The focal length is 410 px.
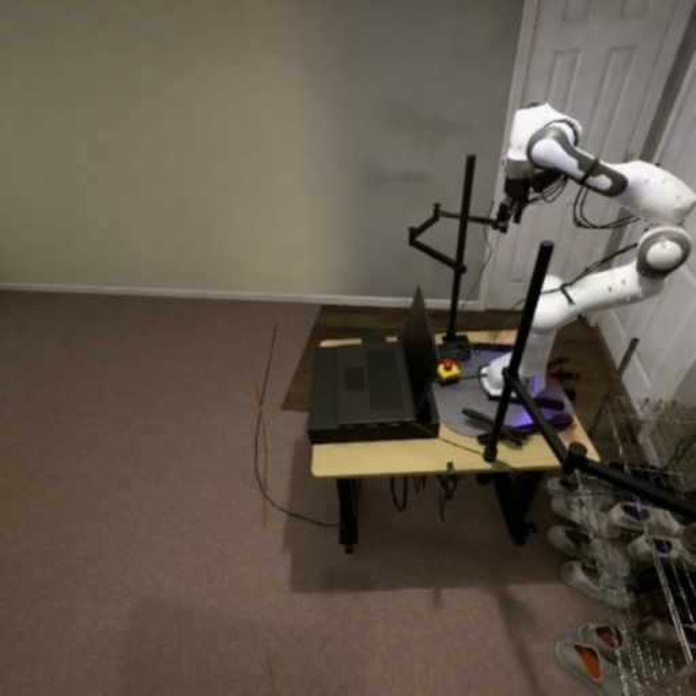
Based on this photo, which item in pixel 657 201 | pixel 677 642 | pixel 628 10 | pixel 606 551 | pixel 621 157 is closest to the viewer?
pixel 657 201

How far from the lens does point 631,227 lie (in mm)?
2391

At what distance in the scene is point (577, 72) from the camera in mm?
2101

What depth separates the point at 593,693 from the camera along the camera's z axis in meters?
1.408

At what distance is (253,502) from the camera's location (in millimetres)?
2052

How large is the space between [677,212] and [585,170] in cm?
24.1

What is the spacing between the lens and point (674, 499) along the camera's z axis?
2.455 feet

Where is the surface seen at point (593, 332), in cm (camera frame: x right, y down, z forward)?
(169.7, -10.8, 282.9)

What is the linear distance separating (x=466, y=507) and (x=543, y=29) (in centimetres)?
236.4

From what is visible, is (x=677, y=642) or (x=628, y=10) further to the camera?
(x=628, y=10)

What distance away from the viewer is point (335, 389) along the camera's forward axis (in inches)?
57.65

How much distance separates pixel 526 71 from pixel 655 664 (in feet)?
8.627

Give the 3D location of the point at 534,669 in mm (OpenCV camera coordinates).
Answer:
(672, 1156, 1470)

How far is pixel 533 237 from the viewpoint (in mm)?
2698

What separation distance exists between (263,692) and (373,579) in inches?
21.81

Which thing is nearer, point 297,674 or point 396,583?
point 297,674

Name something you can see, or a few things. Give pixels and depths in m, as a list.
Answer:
- laptop (413, 364): 1.389 m
- wire shoe rack (689, 673): 1.006 m

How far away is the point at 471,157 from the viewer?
1.288 meters
